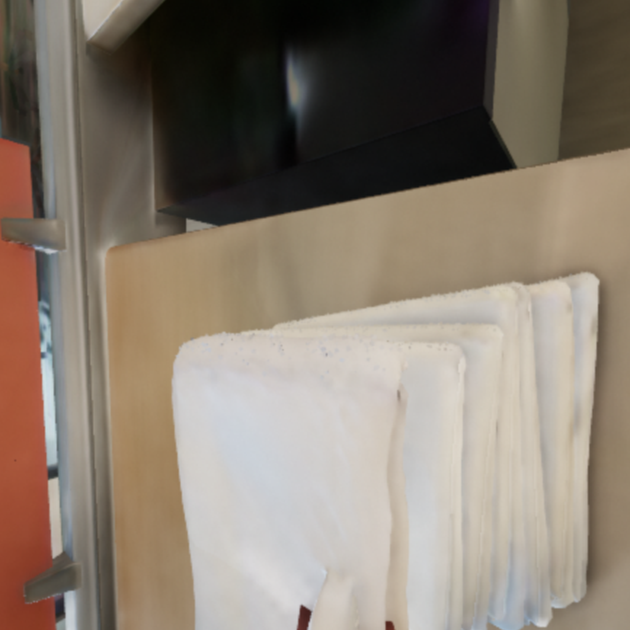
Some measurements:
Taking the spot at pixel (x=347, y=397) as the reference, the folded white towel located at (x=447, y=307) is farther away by 4 inches.
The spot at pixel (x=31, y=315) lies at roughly 23 inches from the camera.
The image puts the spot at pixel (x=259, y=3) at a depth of 19 inches.
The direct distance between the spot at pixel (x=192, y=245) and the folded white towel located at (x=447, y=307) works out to 14 inches.
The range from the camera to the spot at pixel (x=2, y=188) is 22 inches.
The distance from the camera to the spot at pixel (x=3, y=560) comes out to 22 inches.
